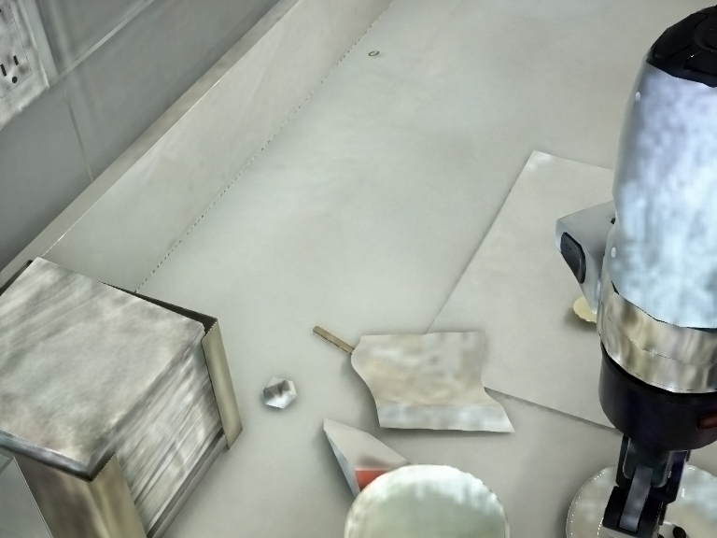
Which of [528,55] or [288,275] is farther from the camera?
[528,55]

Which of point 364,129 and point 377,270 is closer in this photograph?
point 377,270

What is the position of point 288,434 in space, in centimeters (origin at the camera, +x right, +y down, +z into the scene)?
(-5.1, 11.9, 76.6)

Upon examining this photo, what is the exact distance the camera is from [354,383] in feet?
2.614

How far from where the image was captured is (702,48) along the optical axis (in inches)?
16.66

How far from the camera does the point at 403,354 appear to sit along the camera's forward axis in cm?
80.4

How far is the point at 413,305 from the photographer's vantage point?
2.795 ft

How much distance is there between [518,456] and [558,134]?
1.244ft

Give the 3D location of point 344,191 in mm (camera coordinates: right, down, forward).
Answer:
(-13, -70, 964)

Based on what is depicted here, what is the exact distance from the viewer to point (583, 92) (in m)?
1.052

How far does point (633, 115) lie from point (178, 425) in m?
0.378

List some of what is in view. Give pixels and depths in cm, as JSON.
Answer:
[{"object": "crumpled wrapper", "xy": [284, 390], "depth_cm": 78.5}]

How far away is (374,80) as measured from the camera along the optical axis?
1093 mm

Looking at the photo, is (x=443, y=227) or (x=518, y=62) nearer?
(x=443, y=227)

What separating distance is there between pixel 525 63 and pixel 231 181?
1.103 feet

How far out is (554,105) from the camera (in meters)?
1.039

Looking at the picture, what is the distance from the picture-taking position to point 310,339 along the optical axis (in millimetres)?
833

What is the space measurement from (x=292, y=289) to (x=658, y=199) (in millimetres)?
466
